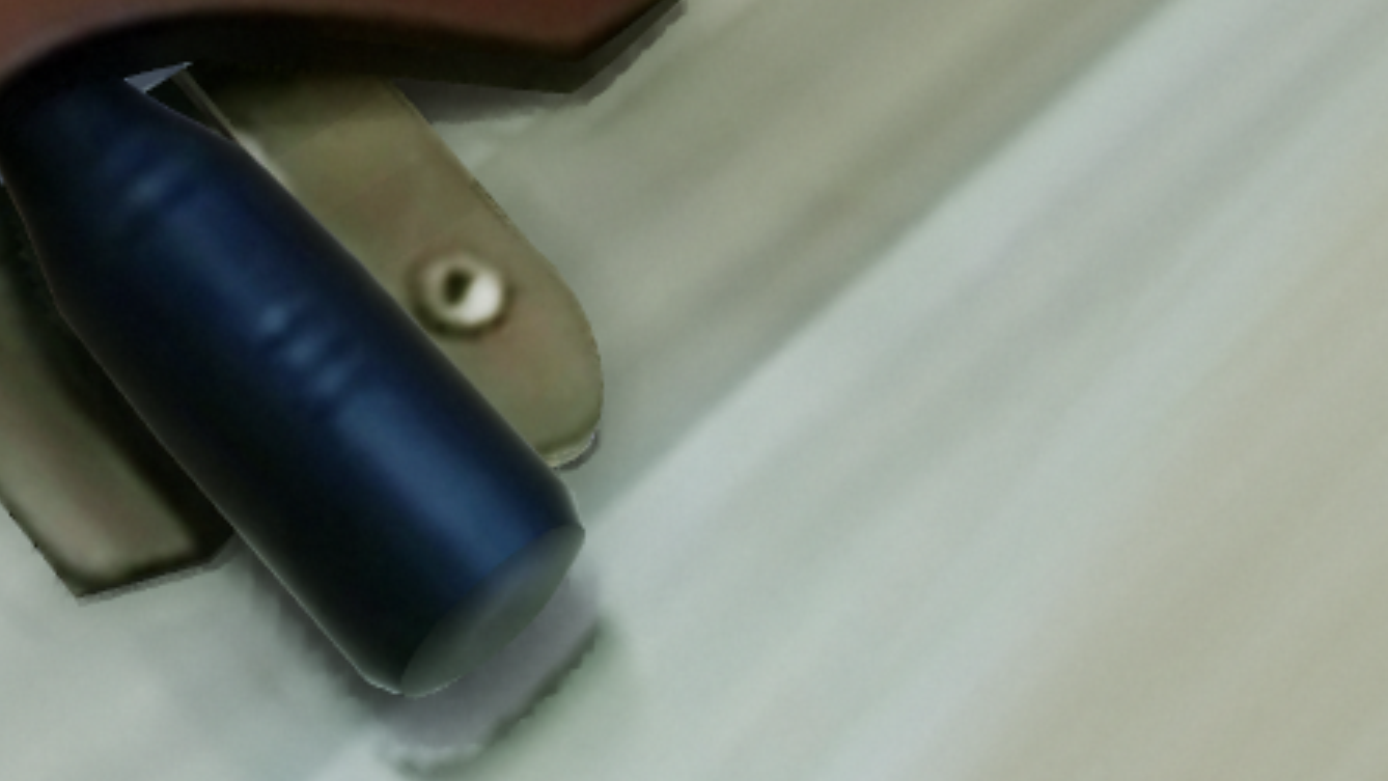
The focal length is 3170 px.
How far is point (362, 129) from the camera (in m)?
0.412
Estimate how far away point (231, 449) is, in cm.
36.3
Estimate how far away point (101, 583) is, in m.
0.376
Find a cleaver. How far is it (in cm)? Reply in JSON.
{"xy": [169, 312], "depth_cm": 36.8}
